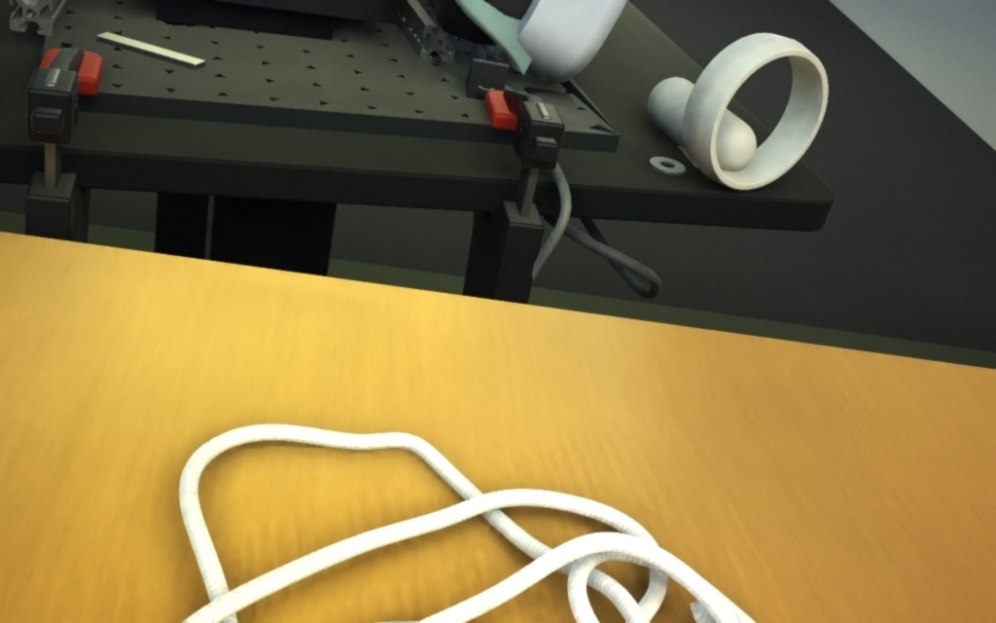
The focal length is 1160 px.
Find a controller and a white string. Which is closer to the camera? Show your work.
Controller: pixel (729, 144), depth: about 62.6 cm
White string: pixel (463, 485), depth: about 40.7 cm
Comparison: 40.7 < 62.6
Closer: white string
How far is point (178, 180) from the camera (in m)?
0.540
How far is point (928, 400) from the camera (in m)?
0.539
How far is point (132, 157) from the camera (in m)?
0.529
